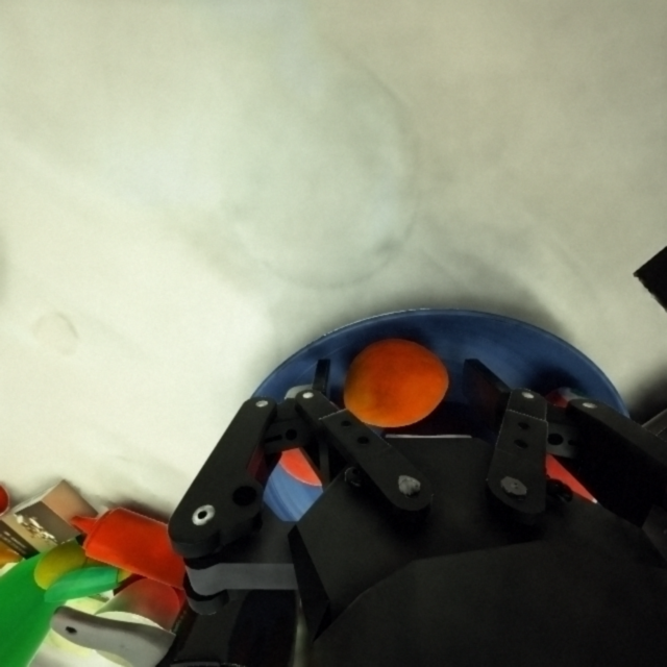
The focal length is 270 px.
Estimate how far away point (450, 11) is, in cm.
12.8
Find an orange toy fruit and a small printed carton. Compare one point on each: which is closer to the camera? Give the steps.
Orange toy fruit: pixel (393, 393), depth ≈ 13.7 cm
Small printed carton: pixel (38, 526), depth ≈ 23.4 cm
Compare the depths: 13.7 < 23.4
Closer to the camera: orange toy fruit
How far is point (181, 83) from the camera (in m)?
0.143
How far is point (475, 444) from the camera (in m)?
0.089
